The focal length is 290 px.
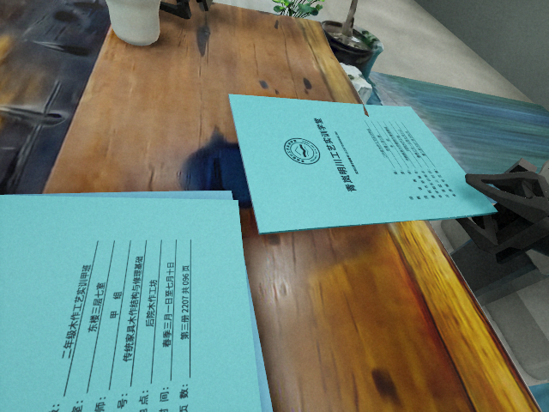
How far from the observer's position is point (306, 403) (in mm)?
190

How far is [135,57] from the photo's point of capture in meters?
0.389

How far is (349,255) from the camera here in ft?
0.880

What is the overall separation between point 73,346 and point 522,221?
43.0cm

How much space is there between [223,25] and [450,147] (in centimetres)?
180.8

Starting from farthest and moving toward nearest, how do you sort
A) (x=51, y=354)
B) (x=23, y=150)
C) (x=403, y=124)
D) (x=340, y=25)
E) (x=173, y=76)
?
(x=340, y=25)
(x=403, y=124)
(x=173, y=76)
(x=23, y=150)
(x=51, y=354)

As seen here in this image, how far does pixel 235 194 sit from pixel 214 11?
43.5 cm

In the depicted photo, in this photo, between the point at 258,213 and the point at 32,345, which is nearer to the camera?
the point at 32,345

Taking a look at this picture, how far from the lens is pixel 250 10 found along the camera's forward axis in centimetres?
57.8

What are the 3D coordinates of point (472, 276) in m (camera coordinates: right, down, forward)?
(0.480, 0.172, 0.704)

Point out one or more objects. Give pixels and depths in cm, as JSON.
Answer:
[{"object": "potted plant", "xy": [309, 9], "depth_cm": 132.6}, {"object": "teal booklet", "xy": [339, 150], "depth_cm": 35.7}]

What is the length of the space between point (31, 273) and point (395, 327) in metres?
0.262

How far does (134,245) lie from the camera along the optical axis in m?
0.211

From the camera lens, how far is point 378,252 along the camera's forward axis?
0.908ft

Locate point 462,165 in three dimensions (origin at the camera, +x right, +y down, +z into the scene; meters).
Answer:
(1.135, -0.246, 1.749)

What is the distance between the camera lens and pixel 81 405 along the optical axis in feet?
0.498

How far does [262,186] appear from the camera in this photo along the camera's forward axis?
0.293 meters

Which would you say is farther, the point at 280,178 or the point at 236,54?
the point at 236,54
